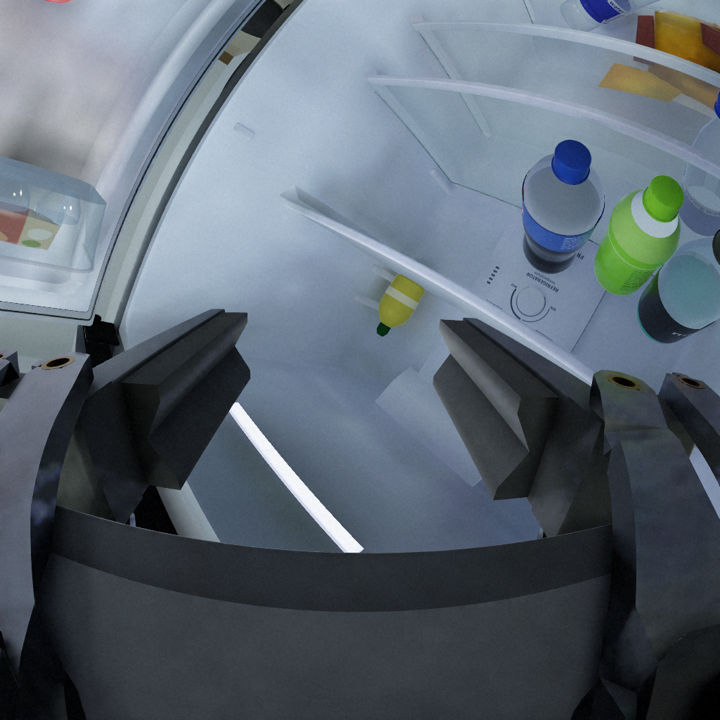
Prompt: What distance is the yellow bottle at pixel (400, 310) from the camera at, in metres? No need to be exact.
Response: Its depth is about 0.55 m.

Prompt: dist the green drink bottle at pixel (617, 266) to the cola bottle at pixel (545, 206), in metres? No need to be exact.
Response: Just about 0.10 m.

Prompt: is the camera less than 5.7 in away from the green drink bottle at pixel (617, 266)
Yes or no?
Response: No

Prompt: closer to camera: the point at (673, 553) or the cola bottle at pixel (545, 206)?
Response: That would be the point at (673, 553).

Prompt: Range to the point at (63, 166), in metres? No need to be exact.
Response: The depth is 0.22 m.

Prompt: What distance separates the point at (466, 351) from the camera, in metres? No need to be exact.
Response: Looks like 0.08 m.

